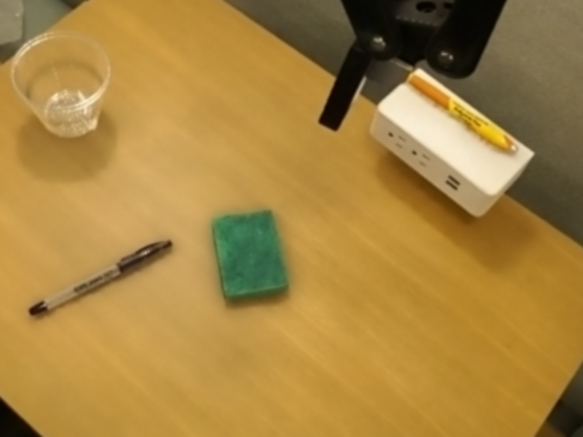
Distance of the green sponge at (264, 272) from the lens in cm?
77.4 cm
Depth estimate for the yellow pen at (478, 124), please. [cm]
78.2 cm
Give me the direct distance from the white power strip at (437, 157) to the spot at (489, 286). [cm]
14.0 cm
